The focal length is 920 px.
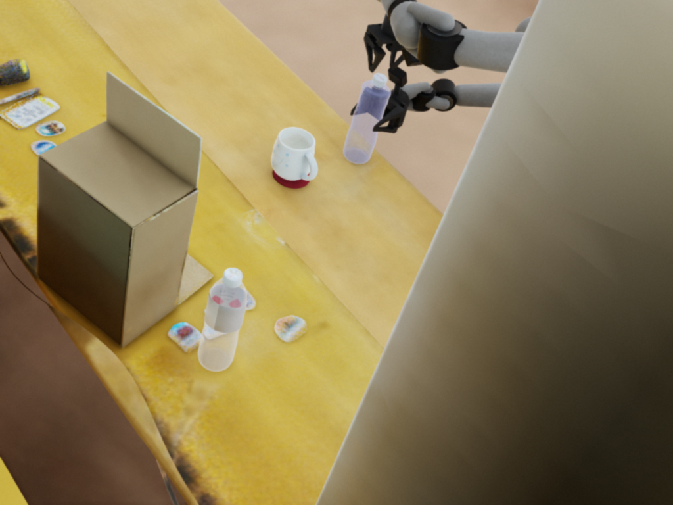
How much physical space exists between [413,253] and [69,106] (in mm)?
834

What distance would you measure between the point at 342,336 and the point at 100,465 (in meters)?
0.934

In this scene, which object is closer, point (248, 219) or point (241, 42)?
point (248, 219)

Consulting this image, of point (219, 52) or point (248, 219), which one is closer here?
point (248, 219)

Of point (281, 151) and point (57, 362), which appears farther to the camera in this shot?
point (57, 362)

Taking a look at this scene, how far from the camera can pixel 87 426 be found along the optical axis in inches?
95.84

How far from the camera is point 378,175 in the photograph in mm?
2223

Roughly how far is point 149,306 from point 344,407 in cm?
39.0

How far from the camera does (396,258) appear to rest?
2.039 meters

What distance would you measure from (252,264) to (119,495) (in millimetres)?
837

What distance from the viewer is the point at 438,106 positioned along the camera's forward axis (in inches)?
88.97

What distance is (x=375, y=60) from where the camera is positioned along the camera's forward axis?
202.3cm

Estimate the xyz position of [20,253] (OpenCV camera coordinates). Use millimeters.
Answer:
(-596, 2, 1742)

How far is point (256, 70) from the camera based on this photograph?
7.903ft

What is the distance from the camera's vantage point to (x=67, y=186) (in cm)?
148.8

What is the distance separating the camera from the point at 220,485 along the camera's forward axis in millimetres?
1500

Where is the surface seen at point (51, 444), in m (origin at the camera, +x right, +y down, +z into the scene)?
(-0.732, 0.494, 2.375)
